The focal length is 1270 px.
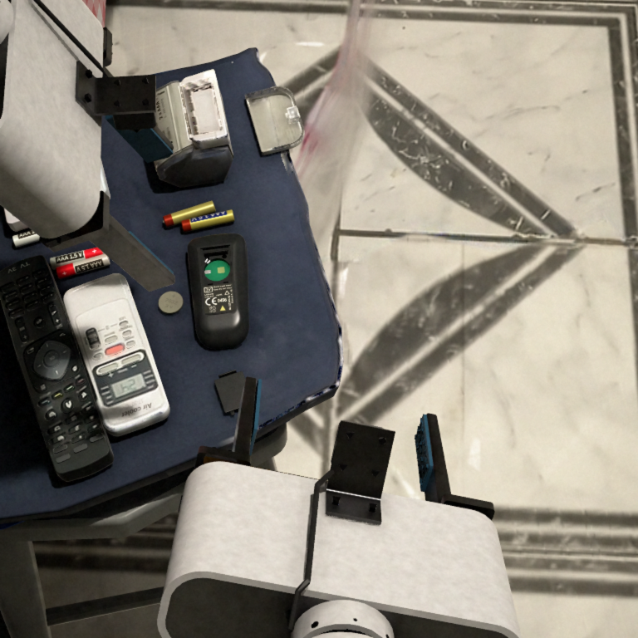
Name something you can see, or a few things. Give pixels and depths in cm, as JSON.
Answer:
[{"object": "gold battery", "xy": [209, 207], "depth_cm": 103.2}, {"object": "black remote control", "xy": [30, 299], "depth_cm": 98.7}, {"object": "white remote control", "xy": [90, 305], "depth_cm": 98.6}, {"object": "black glucose meter", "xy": [228, 271], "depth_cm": 99.7}, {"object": "clear plastic lid", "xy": [279, 125], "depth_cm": 107.4}]

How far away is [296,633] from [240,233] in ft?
1.723

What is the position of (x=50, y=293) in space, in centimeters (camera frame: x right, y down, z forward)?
(-20.9, -2.0, 98.9)

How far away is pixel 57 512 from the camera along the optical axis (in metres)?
0.939

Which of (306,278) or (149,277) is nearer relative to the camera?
(149,277)

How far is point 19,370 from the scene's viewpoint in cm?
98.6

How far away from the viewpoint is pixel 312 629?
0.541 m

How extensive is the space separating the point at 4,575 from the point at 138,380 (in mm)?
283

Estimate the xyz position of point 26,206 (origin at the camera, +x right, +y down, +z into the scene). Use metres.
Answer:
(-0.156, -0.060, 0.679)

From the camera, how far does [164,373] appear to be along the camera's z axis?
976 mm

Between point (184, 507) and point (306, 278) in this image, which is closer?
point (184, 507)

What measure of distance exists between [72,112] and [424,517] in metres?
0.295

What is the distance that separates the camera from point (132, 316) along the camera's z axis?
0.978m

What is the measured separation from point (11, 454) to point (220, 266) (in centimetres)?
21.5

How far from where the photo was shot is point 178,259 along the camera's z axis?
3.356 ft

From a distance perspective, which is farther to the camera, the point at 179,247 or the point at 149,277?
the point at 179,247

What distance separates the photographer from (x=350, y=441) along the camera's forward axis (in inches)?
24.13

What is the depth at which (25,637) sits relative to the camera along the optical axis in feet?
4.049
